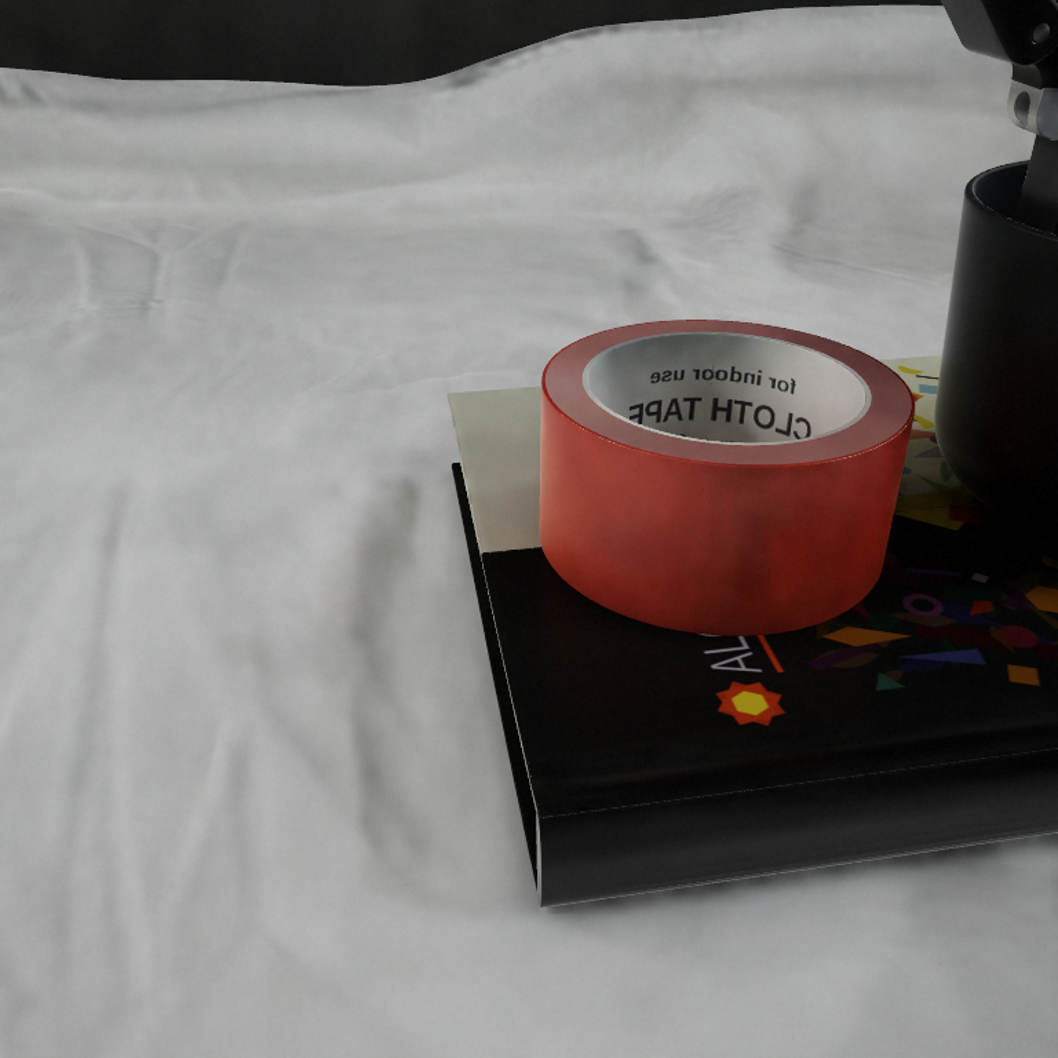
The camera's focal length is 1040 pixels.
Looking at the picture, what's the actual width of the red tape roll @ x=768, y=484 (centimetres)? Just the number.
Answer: 9.1
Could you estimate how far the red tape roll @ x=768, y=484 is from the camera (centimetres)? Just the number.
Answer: 24.1
